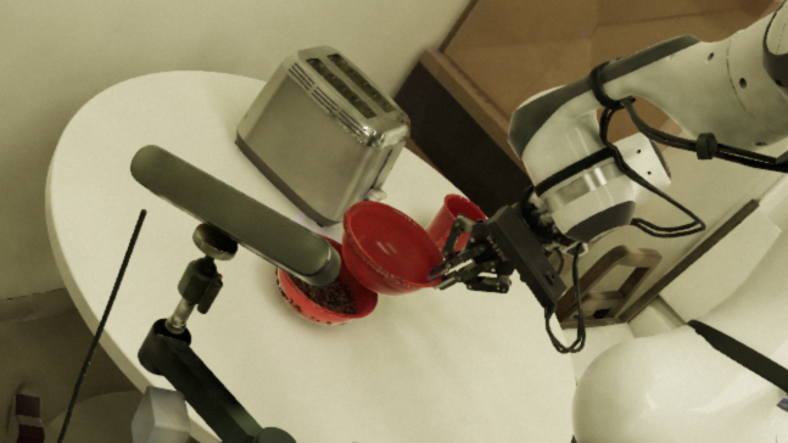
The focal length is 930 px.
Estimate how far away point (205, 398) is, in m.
0.629
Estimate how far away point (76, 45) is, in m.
1.503
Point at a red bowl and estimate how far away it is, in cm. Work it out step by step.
Location: (396, 230)
Edge pixels: (360, 201), (430, 287)
Apparent size = √((430 - 360)² + (287 - 201)²) = 111 px
Physical size ≈ 16.3 cm
Depth = focal length × physical size / apparent size = 930 × 16.3 / 111 = 136.6 cm
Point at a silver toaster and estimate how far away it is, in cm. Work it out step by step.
Location: (344, 157)
Edge pixels: (267, 81), (381, 187)
Apparent size = √((381 - 267)² + (187 - 81)²) = 156 px
Physical size ≈ 24.5 cm
Depth = focal length × physical size / apparent size = 930 × 24.5 / 156 = 146.1 cm
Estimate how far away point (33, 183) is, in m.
1.702
